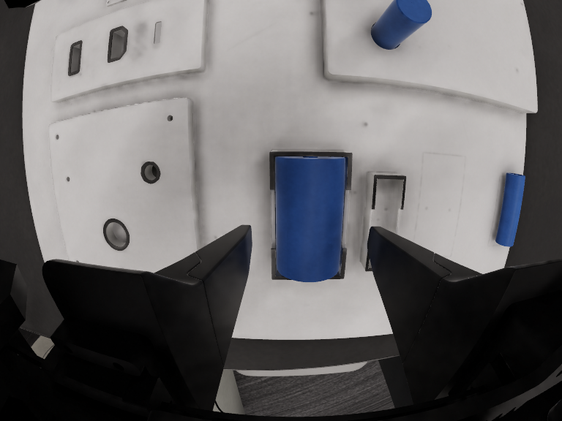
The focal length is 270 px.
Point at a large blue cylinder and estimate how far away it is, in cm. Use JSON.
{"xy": [309, 204], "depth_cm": 11.3}
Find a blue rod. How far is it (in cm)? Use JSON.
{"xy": [506, 232], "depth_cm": 13.6}
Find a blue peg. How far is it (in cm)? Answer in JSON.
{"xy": [407, 18], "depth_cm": 7.6}
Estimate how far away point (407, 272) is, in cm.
7.6
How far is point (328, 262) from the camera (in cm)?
12.3
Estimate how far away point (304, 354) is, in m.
0.18
